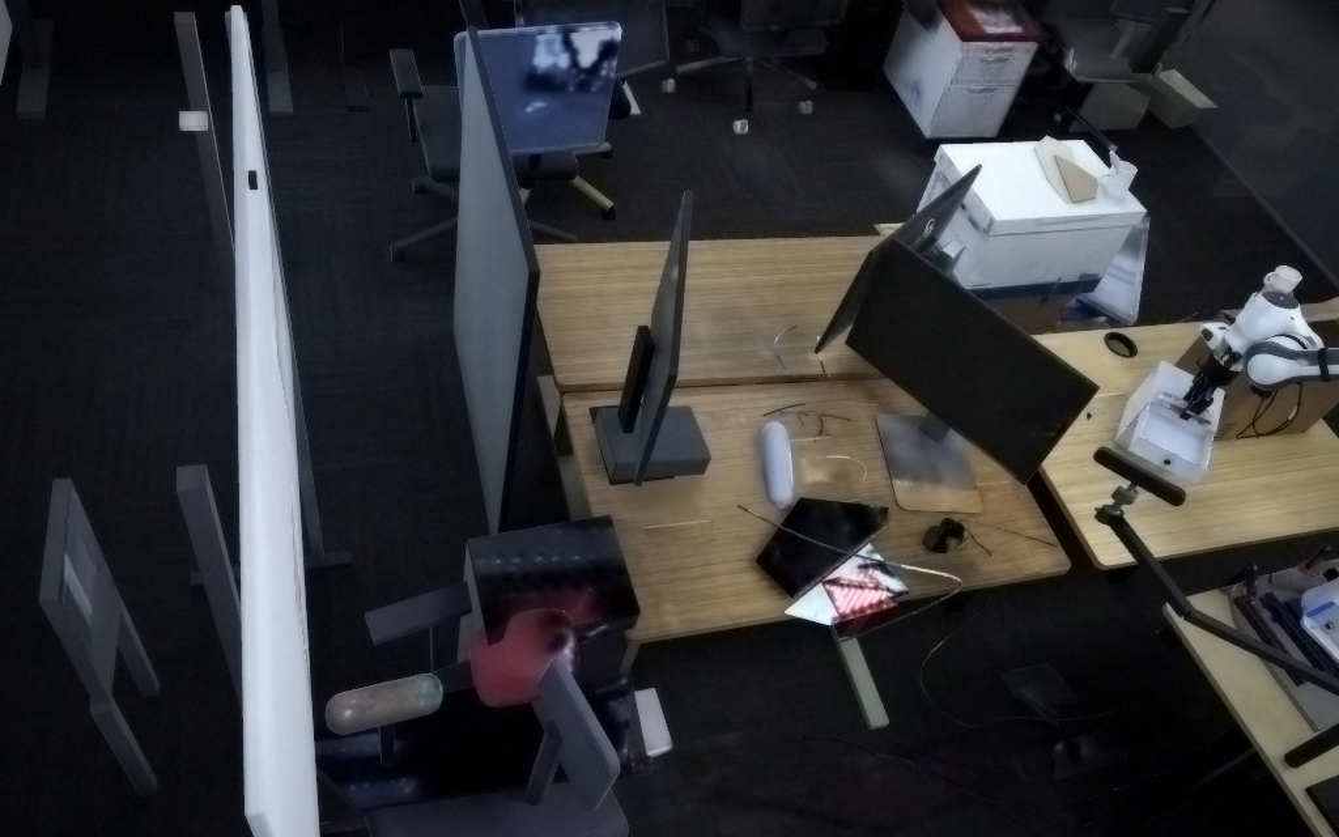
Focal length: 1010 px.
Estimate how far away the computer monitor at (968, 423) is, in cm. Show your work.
True size ≈ 52.2 cm
Opposite edges: (847, 335), (1034, 472)
Size in the image = √((1034 - 847)² + (472 - 335)²) = 232 px
Depth = focal length · true size / size in the image = 1010 · 52.2 / 232 = 227.2 cm
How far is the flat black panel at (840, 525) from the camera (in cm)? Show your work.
True size ≈ 21.8 cm
Opposite edges: (784, 519), (879, 530)
Size in the image = √((879 - 784)² + (530 - 519)²) = 96 px
Depth = focal length · true size / size in the image = 1010 · 21.8 / 96 = 229.4 cm
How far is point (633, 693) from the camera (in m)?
2.662
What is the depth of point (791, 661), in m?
2.847
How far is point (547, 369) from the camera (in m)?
3.360
